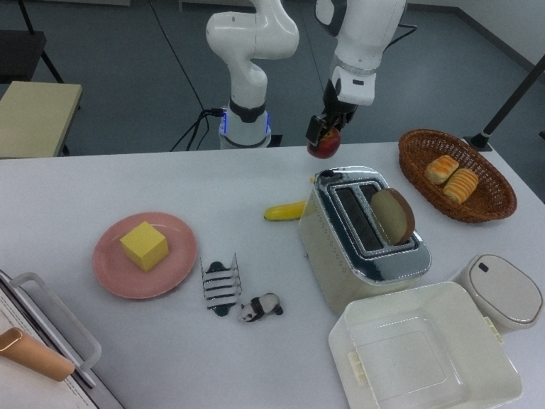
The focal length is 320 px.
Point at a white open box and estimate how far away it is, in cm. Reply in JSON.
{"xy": [389, 346], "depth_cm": 60.9}
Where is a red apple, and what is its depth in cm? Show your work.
Position in the image: (328, 142)
Edges: (309, 153), (341, 137)
Size in the image = sqrt((341 - 309)^2 + (153 - 137)^2) = 36 px
True size: about 8.3 cm
Depth = focal length * true size / size in the image = 320 * 8.3 / 36 = 73.8 cm
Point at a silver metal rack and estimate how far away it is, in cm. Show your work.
Position in the image: (213, 268)
Edges: (218, 261), (226, 315)
Size in the image = sqrt((226 - 218)^2 + (315 - 261)^2) = 55 px
True size: about 11.5 cm
Depth = focal length * true size / size in the image = 320 * 11.5 / 55 = 66.9 cm
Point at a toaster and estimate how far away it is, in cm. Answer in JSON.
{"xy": [343, 272], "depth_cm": 53.9}
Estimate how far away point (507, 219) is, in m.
0.878
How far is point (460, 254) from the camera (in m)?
0.778
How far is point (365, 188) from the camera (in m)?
0.634
